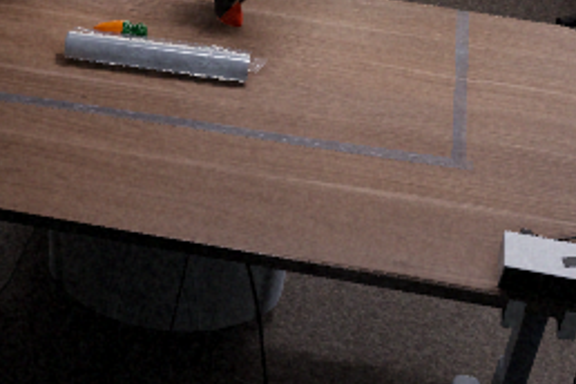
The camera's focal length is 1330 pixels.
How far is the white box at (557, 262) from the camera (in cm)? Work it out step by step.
Real size ≈ 8.8 cm
Edge pixels: (554, 298), (560, 238)
Apparent size = sqrt((560 - 554)^2 + (298 - 238)^2) = 60 px
Depth = focal length * real size / apparent size = 1330 * 8.8 / 60 = 195.1 cm
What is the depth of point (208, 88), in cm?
216.9
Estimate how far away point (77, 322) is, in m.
2.98
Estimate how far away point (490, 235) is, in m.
1.94
